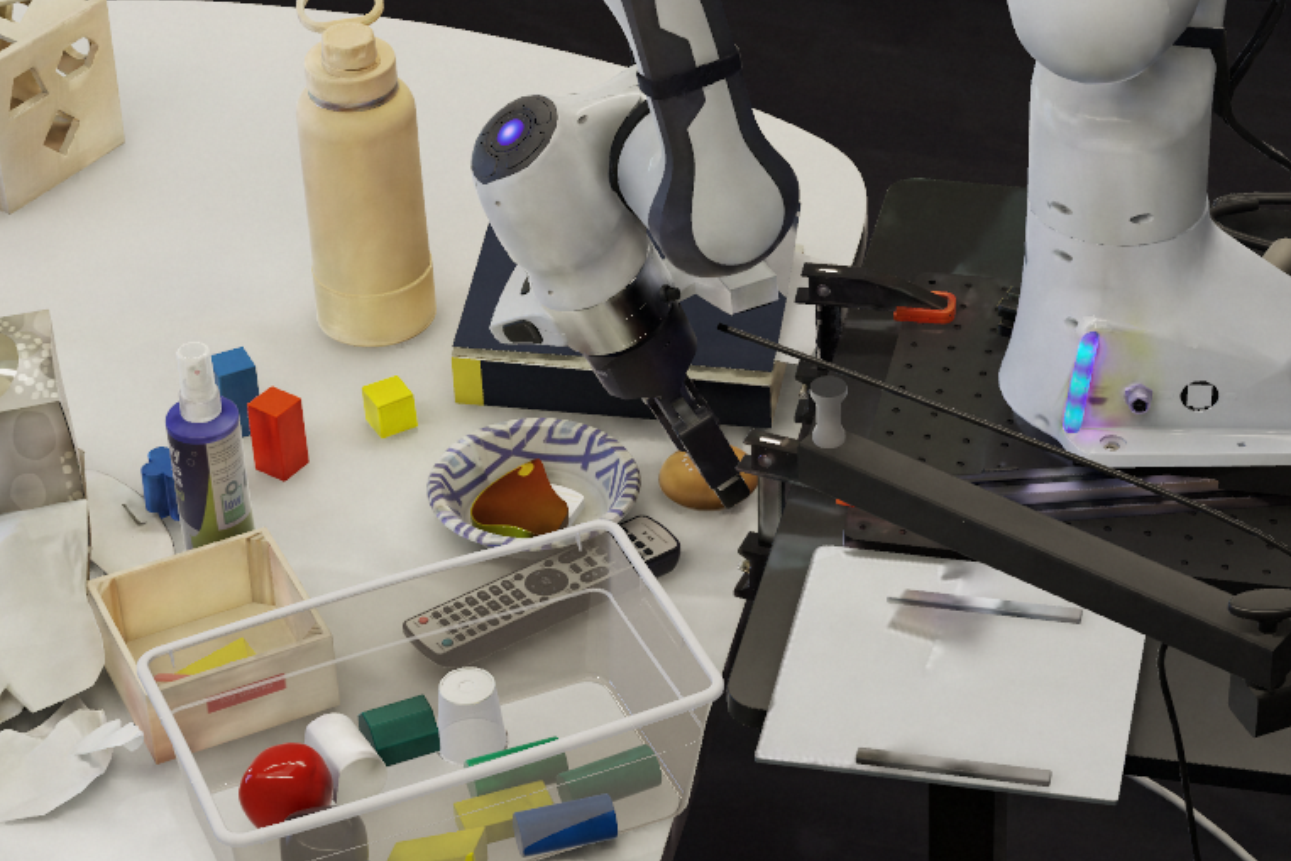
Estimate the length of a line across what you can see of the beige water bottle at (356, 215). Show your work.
Actual size ≈ 8.8 cm
Edge pixels: (308, 220), (424, 208)
Apparent size = sqrt((424 - 308)^2 + (220 - 208)^2) = 117 px
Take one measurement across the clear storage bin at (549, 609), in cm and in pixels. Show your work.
Actual size ≈ 34.1 cm
Edge pixels: (189, 803), (698, 642)
Apparent size = sqrt((698 - 189)^2 + (803 - 642)^2) = 534 px
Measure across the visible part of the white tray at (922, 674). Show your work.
Actual size ≈ 21.4 cm
Edge pixels: (783, 652), (1135, 694)
Apparent size = sqrt((1135 - 783)^2 + (694 - 652)^2) = 354 px
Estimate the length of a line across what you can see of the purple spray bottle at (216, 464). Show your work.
Actual size ≈ 5.0 cm
Edge pixels: (172, 471), (244, 461)
Apparent size = sqrt((244 - 172)^2 + (471 - 461)^2) = 73 px
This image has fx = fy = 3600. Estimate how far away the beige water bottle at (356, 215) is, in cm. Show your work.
Distance = focal length * actual size / apparent size = 3600 * 8.8 / 117 = 270.8 cm
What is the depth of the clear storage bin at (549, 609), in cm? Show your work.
Distance = focal length * actual size / apparent size = 3600 * 34.1 / 534 = 229.9 cm
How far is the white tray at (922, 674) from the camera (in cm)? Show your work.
Distance = focal length * actual size / apparent size = 3600 * 21.4 / 354 = 217.6 cm
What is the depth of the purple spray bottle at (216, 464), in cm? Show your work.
Distance = focal length * actual size / apparent size = 3600 * 5.0 / 73 = 246.6 cm
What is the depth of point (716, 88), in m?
2.288
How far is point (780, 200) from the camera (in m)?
2.332
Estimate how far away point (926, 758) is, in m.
2.111
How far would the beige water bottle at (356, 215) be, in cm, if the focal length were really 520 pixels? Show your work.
Distance = focal length * actual size / apparent size = 520 * 8.8 / 117 = 39.1 cm
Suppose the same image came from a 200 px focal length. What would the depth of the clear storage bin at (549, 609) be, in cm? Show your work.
Distance = focal length * actual size / apparent size = 200 * 34.1 / 534 = 12.8 cm
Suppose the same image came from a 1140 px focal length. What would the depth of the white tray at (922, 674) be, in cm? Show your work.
Distance = focal length * actual size / apparent size = 1140 * 21.4 / 354 = 68.9 cm
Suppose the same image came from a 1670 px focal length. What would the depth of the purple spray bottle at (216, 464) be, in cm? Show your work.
Distance = focal length * actual size / apparent size = 1670 * 5.0 / 73 = 114.4 cm
